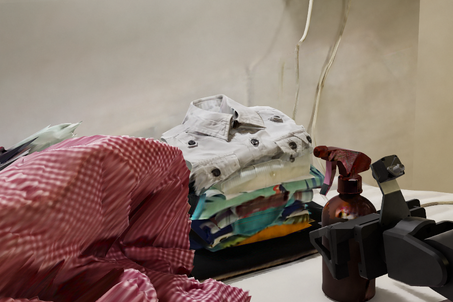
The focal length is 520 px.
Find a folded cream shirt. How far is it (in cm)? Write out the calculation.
Pixel: (260, 179)
Edges: (259, 163), (267, 186)
Size in the image = √((267 - 259)² + (186 - 163)²) = 24 px
Physical size ≈ 3.9 cm
Depth = focal length × physical size / size in the image = 520 × 3.9 / 24 = 84.5 cm
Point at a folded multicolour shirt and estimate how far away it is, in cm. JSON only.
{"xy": [290, 201], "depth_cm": 82.7}
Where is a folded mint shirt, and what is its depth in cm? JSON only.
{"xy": [202, 206], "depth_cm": 77.5}
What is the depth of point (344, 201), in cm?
67.0
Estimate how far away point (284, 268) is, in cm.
78.9
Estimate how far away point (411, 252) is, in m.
0.549
